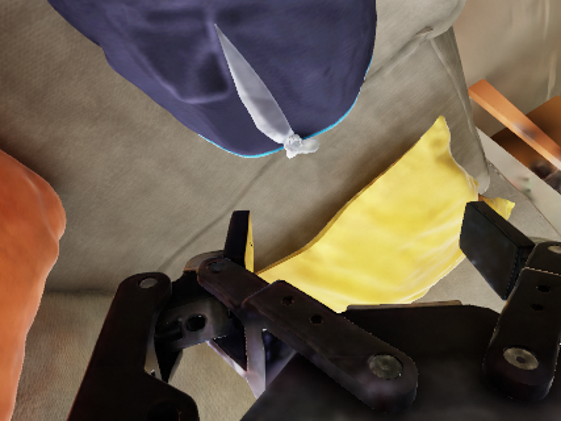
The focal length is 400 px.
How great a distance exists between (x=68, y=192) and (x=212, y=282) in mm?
342

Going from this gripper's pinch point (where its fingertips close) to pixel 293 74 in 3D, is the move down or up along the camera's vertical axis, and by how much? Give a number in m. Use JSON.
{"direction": "up", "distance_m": 0.082}

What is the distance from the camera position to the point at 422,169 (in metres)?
0.496

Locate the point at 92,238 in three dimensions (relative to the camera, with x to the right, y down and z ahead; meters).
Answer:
(-0.207, 0.031, 0.447)

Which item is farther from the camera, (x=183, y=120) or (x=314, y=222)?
(x=314, y=222)

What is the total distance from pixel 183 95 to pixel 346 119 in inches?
13.22

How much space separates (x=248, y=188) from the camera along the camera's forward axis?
53.2cm

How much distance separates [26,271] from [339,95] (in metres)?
0.239

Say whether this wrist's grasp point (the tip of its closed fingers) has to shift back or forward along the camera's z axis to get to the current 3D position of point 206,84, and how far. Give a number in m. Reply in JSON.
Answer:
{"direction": "forward", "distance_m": 0.056}

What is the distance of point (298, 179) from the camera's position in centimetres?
57.1

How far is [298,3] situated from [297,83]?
4.7 cm

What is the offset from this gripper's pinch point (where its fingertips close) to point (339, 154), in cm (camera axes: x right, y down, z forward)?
(5.4, -8.1, 40.0)

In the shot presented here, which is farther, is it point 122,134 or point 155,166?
point 155,166

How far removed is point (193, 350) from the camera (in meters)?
0.576

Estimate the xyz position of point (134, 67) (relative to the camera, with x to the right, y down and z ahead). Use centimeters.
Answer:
(-8.1, -7.9, 22.3)

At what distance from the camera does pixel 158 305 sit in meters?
0.102

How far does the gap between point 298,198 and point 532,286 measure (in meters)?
0.505

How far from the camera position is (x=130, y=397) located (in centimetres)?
7.5

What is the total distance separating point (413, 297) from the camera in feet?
2.316

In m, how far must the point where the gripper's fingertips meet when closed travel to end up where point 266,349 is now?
0.090

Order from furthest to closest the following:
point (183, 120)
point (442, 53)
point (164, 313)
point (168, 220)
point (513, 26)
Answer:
point (513, 26) > point (442, 53) > point (168, 220) > point (183, 120) > point (164, 313)

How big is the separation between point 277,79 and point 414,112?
0.404 metres

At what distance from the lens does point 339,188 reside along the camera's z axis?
0.622m

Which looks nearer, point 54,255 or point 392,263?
point 54,255

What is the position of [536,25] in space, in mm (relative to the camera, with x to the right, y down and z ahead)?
(899, -647, 1382)

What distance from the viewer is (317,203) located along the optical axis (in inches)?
24.52

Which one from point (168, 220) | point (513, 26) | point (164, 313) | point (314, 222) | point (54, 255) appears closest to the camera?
point (164, 313)
